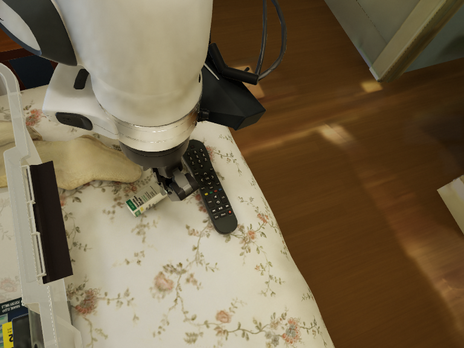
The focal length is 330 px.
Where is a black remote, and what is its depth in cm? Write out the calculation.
Pixel: (223, 225)
Edges: (198, 191), (219, 182)
Apparent size = √((219 − 198)² + (191 − 182)²) = 23 px
Real size ≈ 4.2 cm
Depth = focal length × real size ÷ apparent size = 330 × 4.2 ÷ 23 = 60.3 cm
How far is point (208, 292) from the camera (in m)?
0.54
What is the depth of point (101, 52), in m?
0.19
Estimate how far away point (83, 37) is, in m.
0.19
